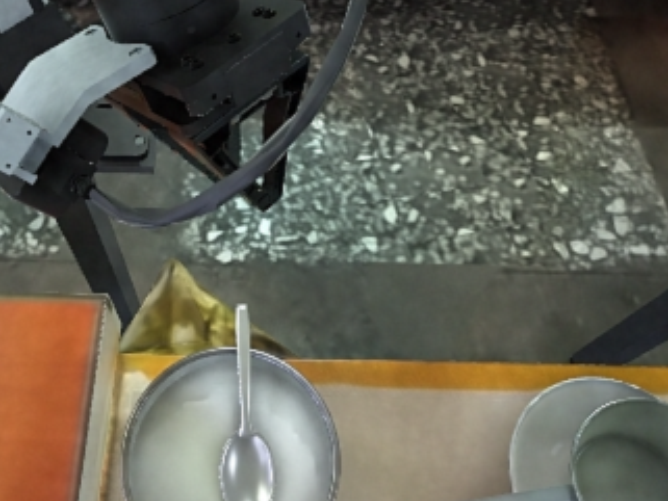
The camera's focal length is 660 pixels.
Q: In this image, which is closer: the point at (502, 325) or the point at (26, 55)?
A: It's the point at (26, 55).
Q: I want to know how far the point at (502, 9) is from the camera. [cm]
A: The depth is 174.1 cm.
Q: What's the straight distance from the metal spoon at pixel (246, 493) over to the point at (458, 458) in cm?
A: My estimate is 20.4 cm.
